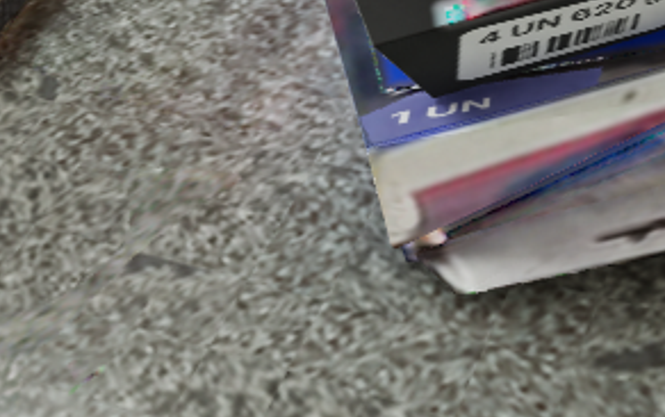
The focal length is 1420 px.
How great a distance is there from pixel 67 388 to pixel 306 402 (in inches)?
3.14

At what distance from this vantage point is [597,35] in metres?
0.45

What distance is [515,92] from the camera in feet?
1.48

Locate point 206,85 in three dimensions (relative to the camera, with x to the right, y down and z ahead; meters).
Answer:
(-0.049, -0.048, 0.557)

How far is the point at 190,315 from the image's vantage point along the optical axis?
48.3 cm

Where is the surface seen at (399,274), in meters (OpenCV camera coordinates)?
(0.023, 0.022, 0.481)

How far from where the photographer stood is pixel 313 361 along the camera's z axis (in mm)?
463

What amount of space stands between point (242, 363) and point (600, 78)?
148 mm

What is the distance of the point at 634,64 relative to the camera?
0.45m

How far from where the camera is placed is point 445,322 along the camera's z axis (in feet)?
1.53

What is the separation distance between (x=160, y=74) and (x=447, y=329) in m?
0.17

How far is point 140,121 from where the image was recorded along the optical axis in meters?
0.55

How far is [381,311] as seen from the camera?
47.2cm

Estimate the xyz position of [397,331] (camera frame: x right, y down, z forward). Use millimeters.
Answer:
(21, 40, 466)

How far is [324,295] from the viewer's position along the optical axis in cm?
48.0

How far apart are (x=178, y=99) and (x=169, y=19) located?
0.160 ft
